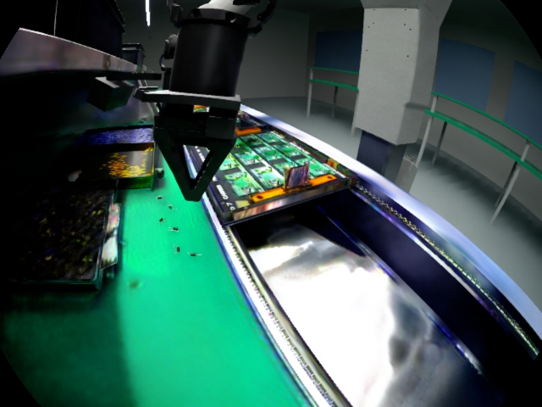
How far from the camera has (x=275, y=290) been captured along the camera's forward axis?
0.962 ft

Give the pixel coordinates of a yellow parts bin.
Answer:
[107, 162]

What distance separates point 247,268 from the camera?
20.4 cm

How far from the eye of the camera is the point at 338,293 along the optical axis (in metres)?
0.287

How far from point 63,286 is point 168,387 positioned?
0.116m

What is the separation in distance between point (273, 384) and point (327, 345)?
0.487ft

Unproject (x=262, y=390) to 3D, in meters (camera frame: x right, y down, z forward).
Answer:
(-0.006, 0.124, 0.101)

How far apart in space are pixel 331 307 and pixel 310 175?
0.685 ft

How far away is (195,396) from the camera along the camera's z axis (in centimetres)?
8.7

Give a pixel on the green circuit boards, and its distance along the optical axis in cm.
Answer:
[292,151], 41.9 cm

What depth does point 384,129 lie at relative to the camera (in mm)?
509

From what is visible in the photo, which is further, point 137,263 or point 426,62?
point 426,62

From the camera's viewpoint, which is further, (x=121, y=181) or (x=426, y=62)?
(x=426, y=62)

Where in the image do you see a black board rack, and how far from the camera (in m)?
(293, 187), 0.291 m

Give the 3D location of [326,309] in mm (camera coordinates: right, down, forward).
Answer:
(79, 149, 267)

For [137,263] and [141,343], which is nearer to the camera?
[141,343]

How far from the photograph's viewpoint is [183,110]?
6.32 inches

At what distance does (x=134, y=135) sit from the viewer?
430mm

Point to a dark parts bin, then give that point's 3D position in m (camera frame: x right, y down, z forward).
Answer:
(72, 236), at (-0.207, 0.035, 0.150)

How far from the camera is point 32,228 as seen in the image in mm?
128

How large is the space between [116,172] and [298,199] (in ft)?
0.962
